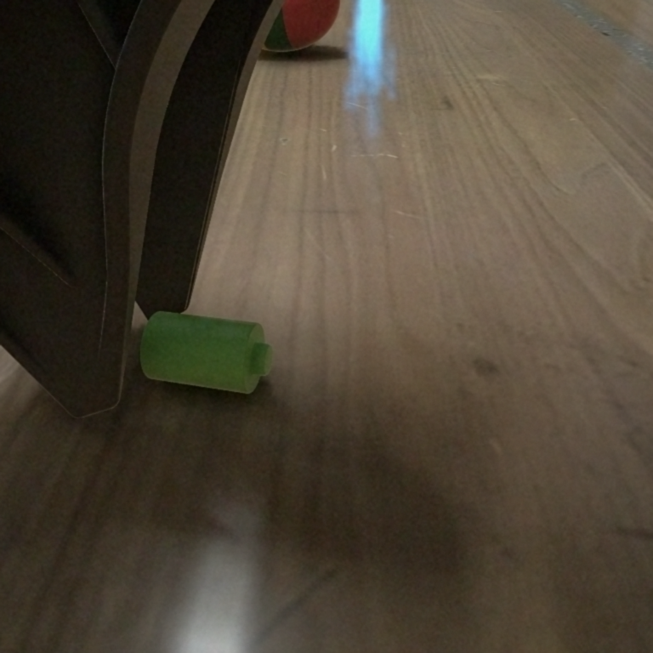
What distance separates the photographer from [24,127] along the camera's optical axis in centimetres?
11.5

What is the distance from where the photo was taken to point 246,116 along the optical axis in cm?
34.0

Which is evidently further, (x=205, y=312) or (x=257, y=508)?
(x=205, y=312)

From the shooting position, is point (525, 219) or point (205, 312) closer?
point (205, 312)

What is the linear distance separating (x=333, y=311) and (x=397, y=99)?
8.19 inches

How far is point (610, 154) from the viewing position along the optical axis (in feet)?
0.975

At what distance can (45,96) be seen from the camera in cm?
11.1

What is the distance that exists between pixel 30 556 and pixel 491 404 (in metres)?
0.101

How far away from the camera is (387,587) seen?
0.121 metres

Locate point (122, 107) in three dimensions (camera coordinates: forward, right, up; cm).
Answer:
(9.8, -2.9, 3.1)

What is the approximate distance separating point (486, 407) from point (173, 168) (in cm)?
9.2

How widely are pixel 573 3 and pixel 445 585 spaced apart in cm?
60.8

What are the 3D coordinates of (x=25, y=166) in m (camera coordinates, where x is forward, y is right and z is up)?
(0.119, -0.051, 0.027)

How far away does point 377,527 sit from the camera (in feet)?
0.432

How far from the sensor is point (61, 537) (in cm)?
13.0

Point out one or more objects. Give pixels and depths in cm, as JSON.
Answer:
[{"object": "green marker cap", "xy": [201, 349], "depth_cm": 15.5}]

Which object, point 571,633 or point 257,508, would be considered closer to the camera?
point 571,633

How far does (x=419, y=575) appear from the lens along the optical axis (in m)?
0.123
